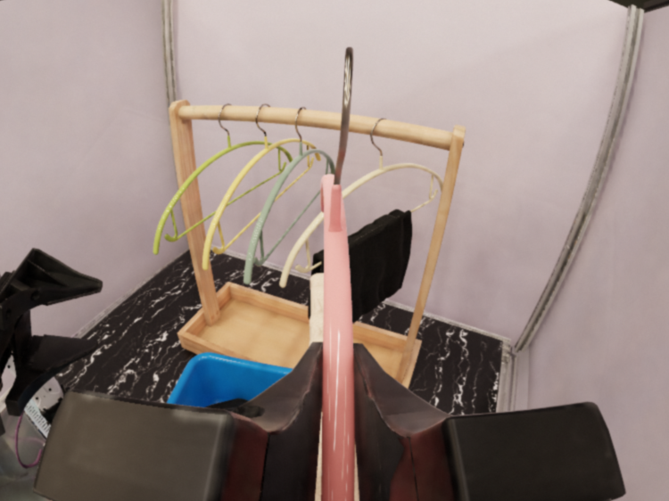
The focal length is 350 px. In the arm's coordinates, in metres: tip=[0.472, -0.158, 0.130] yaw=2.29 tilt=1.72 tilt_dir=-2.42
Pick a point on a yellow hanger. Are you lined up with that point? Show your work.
Yellow hanger: at (204, 262)
Where the gripper would land if lowered straight down: (329, 441)
Gap right in the image ≈ -0.196 m
Gap up in the image ≈ 0.334 m
Image right, in the arm's axes = (cos(yaw), sin(yaw)) = (cos(2.29), sin(2.29)) = (-0.659, 0.752)
Image up, in the arm's axes = (-sin(yaw), cos(yaw)) = (-0.752, -0.659)
Move = gap right × image right + gap up × image up = -0.196 × (-0.659, 0.752) + 0.334 × (-0.752, -0.659) = (-0.122, -0.367) m
Target = tip + move = (0.472, -0.158) + (-0.122, -0.367) = (0.350, -0.525) m
Distance to move = √((-0.122)² + (-0.367)²) = 0.387 m
Lined up (within 0.02 m)? 0.387 ≥ 0.02, so no
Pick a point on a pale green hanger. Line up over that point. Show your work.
Pale green hanger: at (274, 192)
Where the gripper would land if lowered straight down: (329, 441)
Gap right in the image ≈ -0.088 m
Gap up in the image ≈ 0.376 m
Image right, in the arm's axes = (cos(yaw), sin(yaw)) = (cos(2.29), sin(2.29)) = (-0.659, 0.752)
Image up, in the arm's axes = (-sin(yaw), cos(yaw)) = (-0.752, -0.659)
Move = gap right × image right + gap up × image up = -0.088 × (-0.659, 0.752) + 0.376 × (-0.752, -0.659) = (-0.225, -0.314) m
Target = tip + move = (0.472, -0.158) + (-0.225, -0.314) = (0.247, -0.472) m
Distance to move = √((-0.225)² + (-0.314)²) = 0.386 m
Lined up already (within 0.02 m)? 0.386 ≥ 0.02, so no
